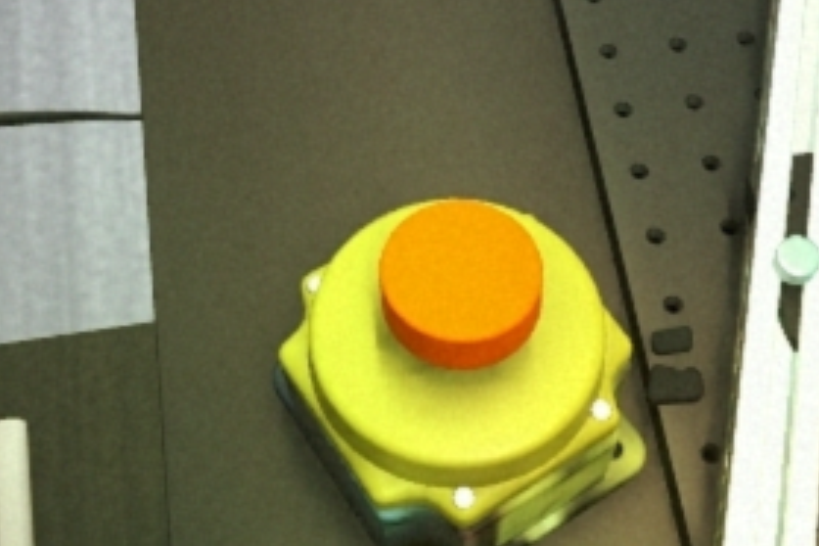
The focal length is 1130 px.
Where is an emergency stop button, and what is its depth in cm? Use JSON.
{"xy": [424, 406], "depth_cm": 28.3}
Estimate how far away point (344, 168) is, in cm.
38.5
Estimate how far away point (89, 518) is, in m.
1.173
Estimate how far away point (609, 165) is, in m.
0.380
